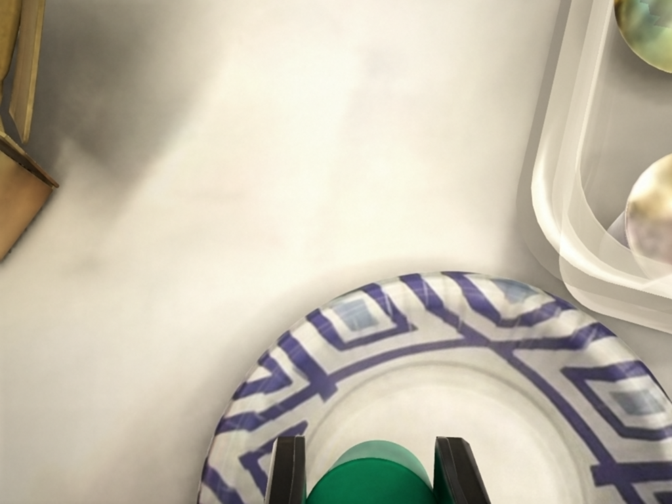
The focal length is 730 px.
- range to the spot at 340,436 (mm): 250
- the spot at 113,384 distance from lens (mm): 260
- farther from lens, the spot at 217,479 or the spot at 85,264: spot at 85,264
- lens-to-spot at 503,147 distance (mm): 275
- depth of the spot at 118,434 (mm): 256
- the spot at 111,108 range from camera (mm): 285
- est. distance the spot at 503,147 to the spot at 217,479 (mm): 157
